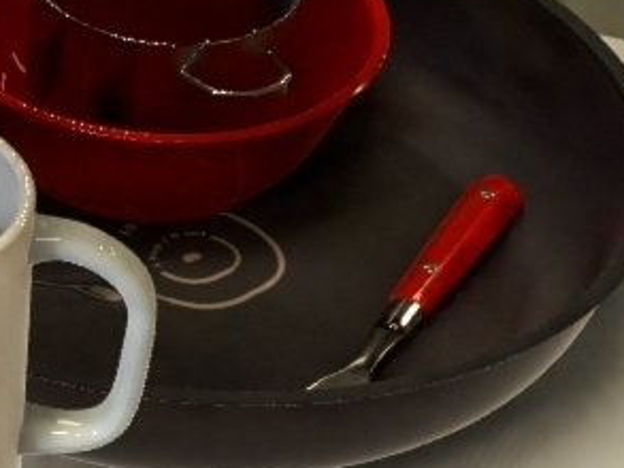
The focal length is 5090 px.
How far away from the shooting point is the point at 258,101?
1.725 metres

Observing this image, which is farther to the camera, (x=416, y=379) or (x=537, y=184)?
(x=537, y=184)

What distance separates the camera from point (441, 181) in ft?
5.806

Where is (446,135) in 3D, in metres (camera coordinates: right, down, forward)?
(0.047, -0.035, 1.788)

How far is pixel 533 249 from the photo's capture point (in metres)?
1.736

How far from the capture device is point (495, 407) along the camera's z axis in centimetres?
163.6

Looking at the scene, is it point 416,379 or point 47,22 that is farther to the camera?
point 47,22

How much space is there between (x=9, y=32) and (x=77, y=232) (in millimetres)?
409

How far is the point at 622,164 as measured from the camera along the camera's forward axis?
1.718 m

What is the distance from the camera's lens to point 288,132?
169.4cm

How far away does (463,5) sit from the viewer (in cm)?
179.4

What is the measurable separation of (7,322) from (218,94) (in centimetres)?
32.2

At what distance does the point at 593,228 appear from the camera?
67.89 inches

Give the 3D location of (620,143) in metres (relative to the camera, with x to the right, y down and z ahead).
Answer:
(0.104, -0.031, 1.724)

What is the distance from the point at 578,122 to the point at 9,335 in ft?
1.369

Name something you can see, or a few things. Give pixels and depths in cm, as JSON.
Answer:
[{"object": "red handled utensil", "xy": [416, 290], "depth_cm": 169.5}]

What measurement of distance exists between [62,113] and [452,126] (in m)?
0.149
